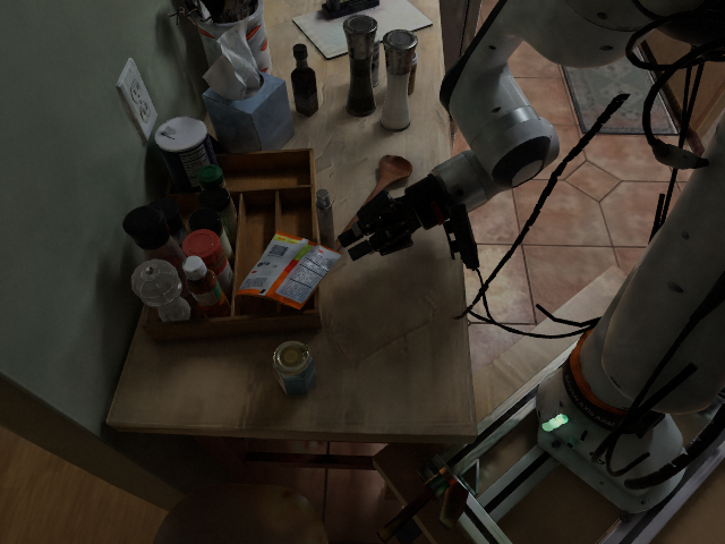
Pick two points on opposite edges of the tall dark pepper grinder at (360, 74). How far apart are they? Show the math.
True size ≈ 20.0 cm
Endpoints: (360, 15), (360, 117)
Apparent size = 117 - 15 = 102 px
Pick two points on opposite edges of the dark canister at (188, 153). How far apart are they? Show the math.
True size ≈ 8.4 cm
Endpoints: (166, 164), (211, 144)
Apparent size = √((211 - 166)² + (164 - 144)²) = 49 px
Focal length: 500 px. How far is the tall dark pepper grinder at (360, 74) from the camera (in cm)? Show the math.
Distance from the camera = focal length × true size / apparent size = 500 × 20.0 / 102 = 98.0 cm
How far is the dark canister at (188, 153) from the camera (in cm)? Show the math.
Distance from the camera = focal length × true size / apparent size = 500 × 8.4 / 49 = 85.7 cm
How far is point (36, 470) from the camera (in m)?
1.565
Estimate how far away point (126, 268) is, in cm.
79.1
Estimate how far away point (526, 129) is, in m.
0.641
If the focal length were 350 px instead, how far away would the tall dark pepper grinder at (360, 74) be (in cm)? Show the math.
Distance from the camera = focal length × true size / apparent size = 350 × 20.0 / 102 = 68.6 cm
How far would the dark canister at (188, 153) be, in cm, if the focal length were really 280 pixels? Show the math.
Distance from the camera = focal length × true size / apparent size = 280 × 8.4 / 49 = 48.0 cm
